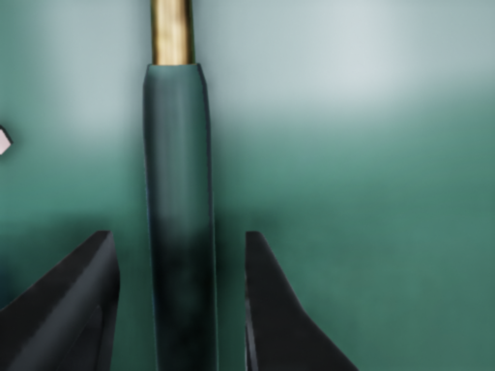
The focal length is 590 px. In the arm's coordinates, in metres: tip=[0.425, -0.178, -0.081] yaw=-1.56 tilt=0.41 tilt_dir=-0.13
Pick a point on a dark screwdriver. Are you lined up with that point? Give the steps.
Dark screwdriver: pixel (186, 108)
Spot straight below the gripper: (184, 231)
Error right in the picture ≈ 0.002 m
Error up in the picture ≈ 0.029 m
Picture right, in the arm's axes = (cos(yaw), sin(yaw)) = (cos(-1.56), sin(-1.56)) = (0.011, -1.000)
Picture up, in the arm's axes = (-sin(yaw), cos(yaw)) = (1.000, 0.011)
Move = error right * picture right + error up * picture up = 0.002 * (0.011, -1.000) + 0.029 * (1.000, 0.011) = (0.029, -0.002) m
Target = tip + move = (0.425, -0.178) + (0.029, -0.002) = (0.454, -0.180) m
Distance to move = sqrt(0.029^2 + (-0.002)^2) = 0.029 m
Lined up (within 0.02 m)? 0.029 >= 0.02, so no
